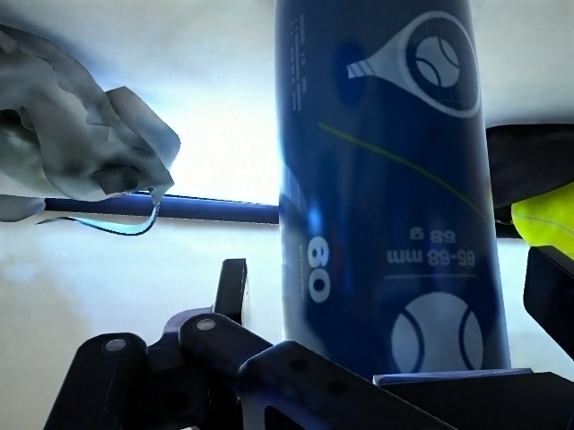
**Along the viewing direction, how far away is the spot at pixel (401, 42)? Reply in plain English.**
The spot at pixel (401, 42) sits about 6.1 in away.

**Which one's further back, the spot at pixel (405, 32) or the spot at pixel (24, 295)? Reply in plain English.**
The spot at pixel (24, 295) lies farther out.

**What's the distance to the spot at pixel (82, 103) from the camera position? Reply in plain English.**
Approximately 9.8 in.

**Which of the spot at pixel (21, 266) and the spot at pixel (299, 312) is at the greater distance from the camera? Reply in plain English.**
Farther: the spot at pixel (21, 266)

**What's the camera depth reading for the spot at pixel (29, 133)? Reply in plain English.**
About 11.7 in from the camera.

